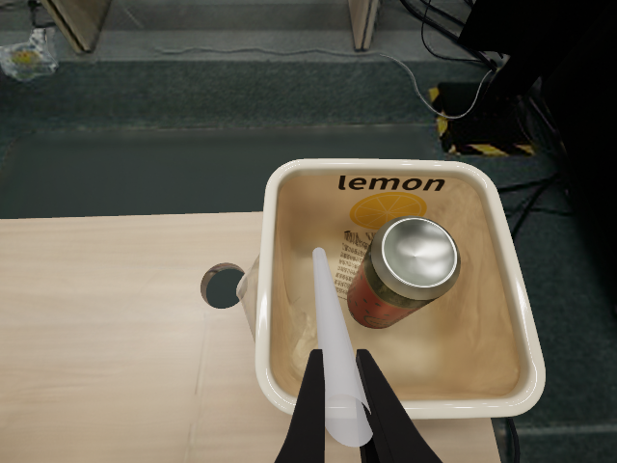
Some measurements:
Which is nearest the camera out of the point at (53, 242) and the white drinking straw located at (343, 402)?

the white drinking straw located at (343, 402)

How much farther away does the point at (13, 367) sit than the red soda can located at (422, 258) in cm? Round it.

10 centimeters

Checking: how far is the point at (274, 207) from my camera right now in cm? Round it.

21 centimeters

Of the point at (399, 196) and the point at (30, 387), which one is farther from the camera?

the point at (30, 387)

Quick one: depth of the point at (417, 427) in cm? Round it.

29 centimeters

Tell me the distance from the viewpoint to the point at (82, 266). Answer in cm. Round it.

35 centimeters

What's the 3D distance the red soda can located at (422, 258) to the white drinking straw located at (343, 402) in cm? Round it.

13 centimeters

